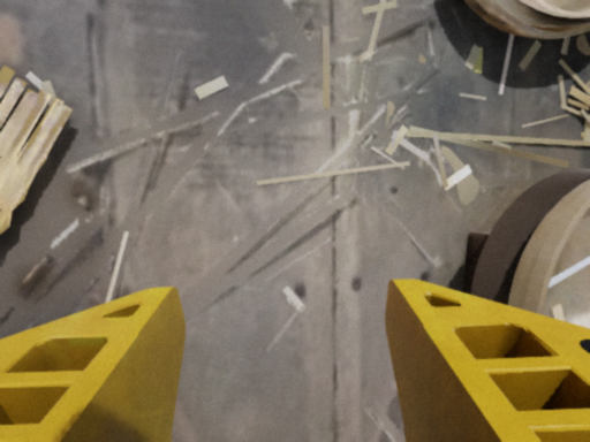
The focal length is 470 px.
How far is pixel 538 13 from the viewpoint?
275 millimetres

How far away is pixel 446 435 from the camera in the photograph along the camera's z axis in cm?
6.5

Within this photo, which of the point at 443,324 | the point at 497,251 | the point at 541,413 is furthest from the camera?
the point at 497,251

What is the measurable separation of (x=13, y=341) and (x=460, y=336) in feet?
0.23

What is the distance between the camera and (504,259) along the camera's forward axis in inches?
9.68

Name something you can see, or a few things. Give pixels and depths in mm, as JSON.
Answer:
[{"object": "square bamboo mat", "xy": [30, 107], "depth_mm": 223}]

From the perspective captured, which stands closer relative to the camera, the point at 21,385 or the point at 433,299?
the point at 21,385

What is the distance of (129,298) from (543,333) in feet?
0.23

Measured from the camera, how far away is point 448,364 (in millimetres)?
62

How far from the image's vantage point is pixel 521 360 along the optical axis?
62mm

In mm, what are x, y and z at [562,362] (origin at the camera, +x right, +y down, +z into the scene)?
(35, 19, 62)

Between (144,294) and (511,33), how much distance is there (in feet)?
1.03

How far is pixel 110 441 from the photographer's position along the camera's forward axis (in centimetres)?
6.3

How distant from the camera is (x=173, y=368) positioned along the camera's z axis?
9.2cm

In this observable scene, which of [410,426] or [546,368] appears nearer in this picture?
[546,368]

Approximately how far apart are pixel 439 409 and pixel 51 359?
0.06 meters

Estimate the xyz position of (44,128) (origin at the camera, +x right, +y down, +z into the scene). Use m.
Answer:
(-0.121, -0.045, 0.226)

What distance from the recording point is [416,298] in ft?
0.27
